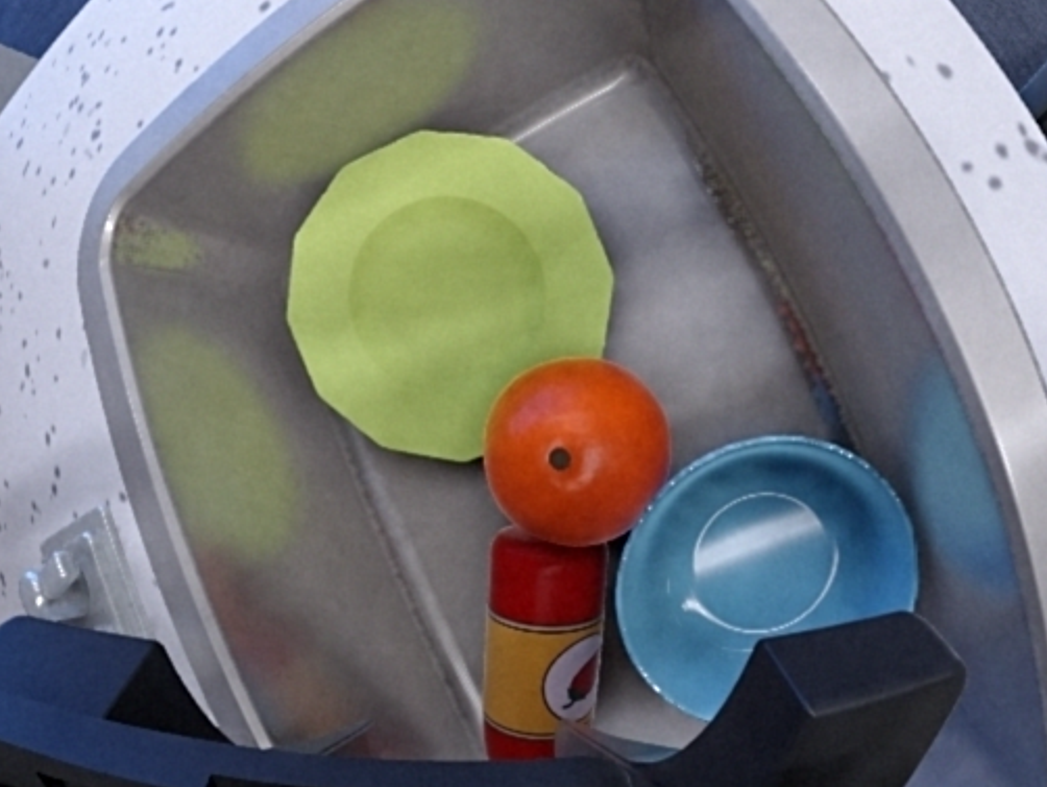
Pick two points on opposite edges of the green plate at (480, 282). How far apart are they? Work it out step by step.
Physical size ≈ 9.8 cm
Opposite edges: (317, 388), (569, 184)
Size in pixels = sqrt((569 - 317)^2 + (388 - 184)^2) = 324 px
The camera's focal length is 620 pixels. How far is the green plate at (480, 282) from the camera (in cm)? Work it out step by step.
Distance from the camera = focal length * physical size / size in pixels = 620 * 9.8 / 324 = 18.8 cm
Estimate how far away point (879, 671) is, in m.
0.04
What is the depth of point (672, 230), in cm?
17.3
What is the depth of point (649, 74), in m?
0.17
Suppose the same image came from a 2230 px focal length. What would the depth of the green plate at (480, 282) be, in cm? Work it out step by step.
Distance from the camera = focal length * physical size / size in pixels = 2230 * 9.8 / 324 = 67.5 cm
